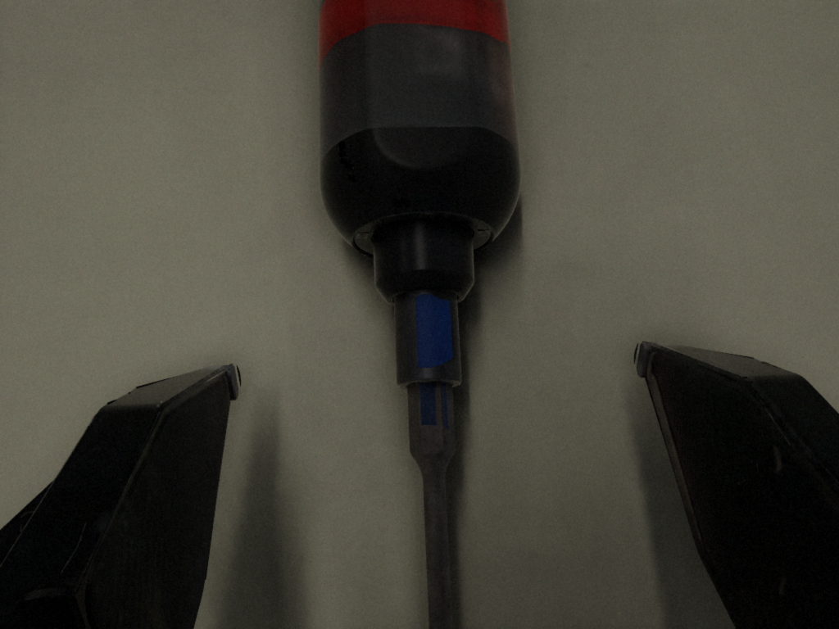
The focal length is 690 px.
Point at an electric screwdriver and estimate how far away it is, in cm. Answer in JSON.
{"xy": [390, 169], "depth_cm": 10.1}
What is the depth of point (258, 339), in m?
0.126
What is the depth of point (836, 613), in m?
0.062
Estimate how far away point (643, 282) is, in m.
0.132
